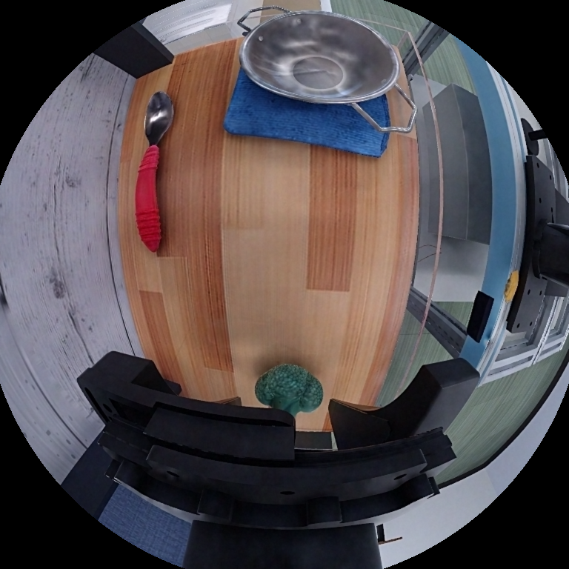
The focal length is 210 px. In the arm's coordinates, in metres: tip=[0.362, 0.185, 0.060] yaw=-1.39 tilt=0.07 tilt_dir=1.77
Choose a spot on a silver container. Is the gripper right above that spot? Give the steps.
Silver container: at (338, 74)
Going straight down, the gripper lands at: (288, 377)
Gap right in the image ≈ 0.031 m
Gap up in the image ≈ 0.241 m
Image right, in the arm's axes = (cos(yaw), sin(yaw)) = (cos(-1.39), sin(-1.39)) = (0.180, -0.984)
Image up, in the arm's axes = (-sin(yaw), cos(yaw)) = (0.984, 0.180)
Move = gap right * image right + gap up * image up = 0.031 * (0.180, -0.984) + 0.241 * (0.984, 0.180) = (0.243, 0.013) m
New position = tip + move = (0.362, 0.185) + (0.243, 0.013) = (0.605, 0.198) m
Length of the move = sqrt(0.243^2 + 0.013^2) = 0.243 m
Lined up (within 0.02 m)? 0.243 >= 0.02, so no
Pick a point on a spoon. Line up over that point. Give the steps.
Spoon: at (144, 215)
Going straight down, the gripper lands at: (288, 377)
Gap right in the image ≈ -0.107 m
Gap up in the image ≈ 0.138 m
Image right, in the arm's axes = (cos(yaw), sin(yaw)) = (cos(-1.39), sin(-1.39)) = (0.180, -0.984)
Image up, in the arm's axes = (-sin(yaw), cos(yaw)) = (0.984, 0.180)
Move = gap right * image right + gap up * image up = -0.107 * (0.180, -0.984) + 0.138 * (0.984, 0.180) = (0.117, 0.130) m
New position = tip + move = (0.362, 0.185) + (0.117, 0.130) = (0.479, 0.315) m
Length of the move = sqrt(0.117^2 + 0.130^2) = 0.175 m
Lined up already (within 0.02 m)? 0.175 >= 0.02, so no
